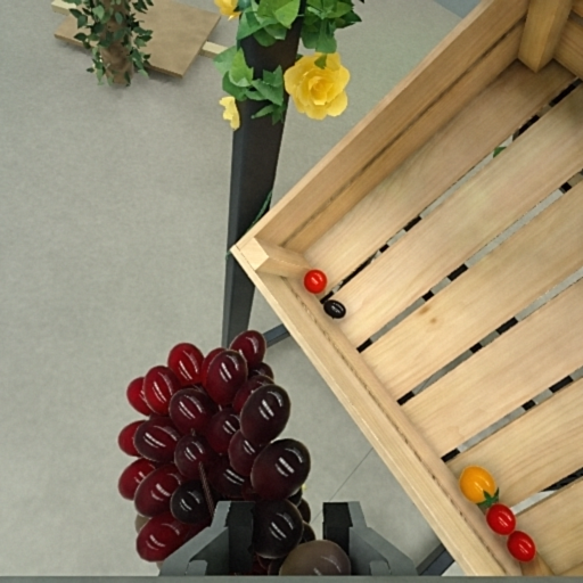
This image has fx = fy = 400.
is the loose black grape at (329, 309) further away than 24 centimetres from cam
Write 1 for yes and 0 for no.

1

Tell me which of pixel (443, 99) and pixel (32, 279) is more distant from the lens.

pixel (32, 279)

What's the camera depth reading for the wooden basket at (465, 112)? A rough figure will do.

roughly 44 centimetres

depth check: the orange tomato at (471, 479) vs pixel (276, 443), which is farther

the orange tomato at (471, 479)

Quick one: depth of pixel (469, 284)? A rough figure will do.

roughly 43 centimetres

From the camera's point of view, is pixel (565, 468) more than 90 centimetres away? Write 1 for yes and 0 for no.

0

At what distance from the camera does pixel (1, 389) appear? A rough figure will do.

roughly 67 centimetres

